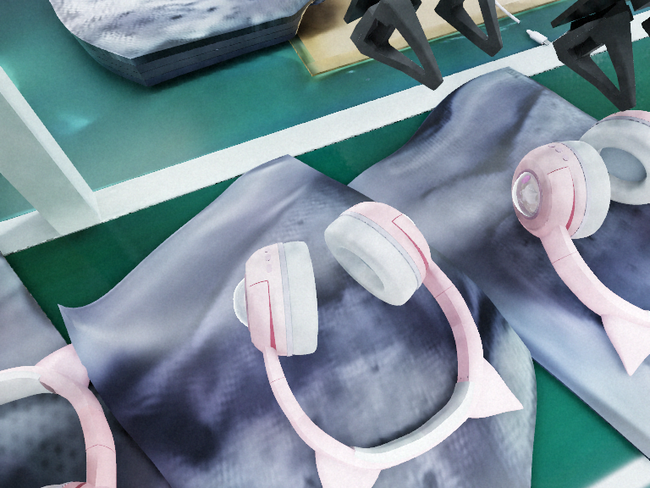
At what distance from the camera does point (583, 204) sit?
0.390 m

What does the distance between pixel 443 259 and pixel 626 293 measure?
0.169 metres

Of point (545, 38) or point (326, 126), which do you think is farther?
point (545, 38)

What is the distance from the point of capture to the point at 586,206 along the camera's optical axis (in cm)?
39.1

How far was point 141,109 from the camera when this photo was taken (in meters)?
0.541

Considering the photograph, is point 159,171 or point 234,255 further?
point 159,171

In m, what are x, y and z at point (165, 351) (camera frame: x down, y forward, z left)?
(0.090, 0.389, 0.135)

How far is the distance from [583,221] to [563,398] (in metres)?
0.152

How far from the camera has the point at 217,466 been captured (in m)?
0.352

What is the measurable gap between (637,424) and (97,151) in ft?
1.902

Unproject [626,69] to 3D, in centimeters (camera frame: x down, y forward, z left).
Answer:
(-14.4, 37.9, -24.8)

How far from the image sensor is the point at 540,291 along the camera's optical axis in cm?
42.8

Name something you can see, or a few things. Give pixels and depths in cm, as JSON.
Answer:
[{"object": "pink headphones", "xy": [292, 303], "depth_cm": 33.4}]

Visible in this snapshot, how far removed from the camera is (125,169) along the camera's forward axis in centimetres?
49.8

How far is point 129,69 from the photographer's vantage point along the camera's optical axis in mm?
532

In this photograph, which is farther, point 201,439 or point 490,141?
point 490,141

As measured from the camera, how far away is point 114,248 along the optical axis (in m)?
0.452
